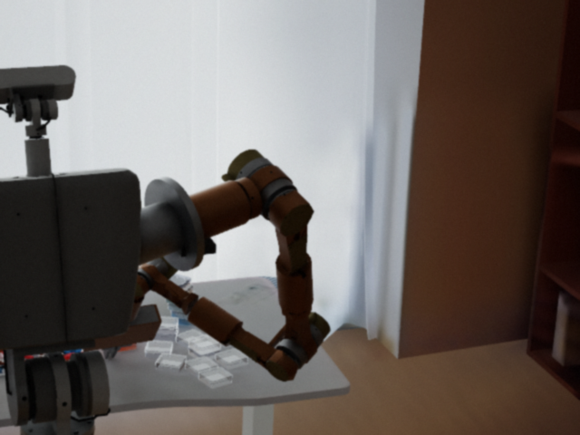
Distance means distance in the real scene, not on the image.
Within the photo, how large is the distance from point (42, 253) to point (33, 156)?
0.17 metres

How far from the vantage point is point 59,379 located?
2.39 m

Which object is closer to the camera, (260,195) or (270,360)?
(260,195)

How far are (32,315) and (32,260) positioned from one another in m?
0.09

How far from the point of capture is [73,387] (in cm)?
241.0

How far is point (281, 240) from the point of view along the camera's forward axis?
2615mm

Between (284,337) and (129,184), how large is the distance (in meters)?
0.61

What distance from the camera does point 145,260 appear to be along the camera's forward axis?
245.3 cm

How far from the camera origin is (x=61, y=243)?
7.692 feet

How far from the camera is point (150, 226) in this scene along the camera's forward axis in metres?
2.44

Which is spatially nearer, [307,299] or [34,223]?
[34,223]

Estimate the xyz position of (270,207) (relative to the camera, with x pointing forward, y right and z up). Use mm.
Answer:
(2559, -34, 18)

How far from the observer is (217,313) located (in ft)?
9.44

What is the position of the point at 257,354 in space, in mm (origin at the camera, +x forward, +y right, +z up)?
(2851, -63, -267)

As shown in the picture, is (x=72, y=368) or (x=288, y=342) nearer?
(x=72, y=368)

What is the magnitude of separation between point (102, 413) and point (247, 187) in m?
0.46

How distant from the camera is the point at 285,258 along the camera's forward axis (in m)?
2.66
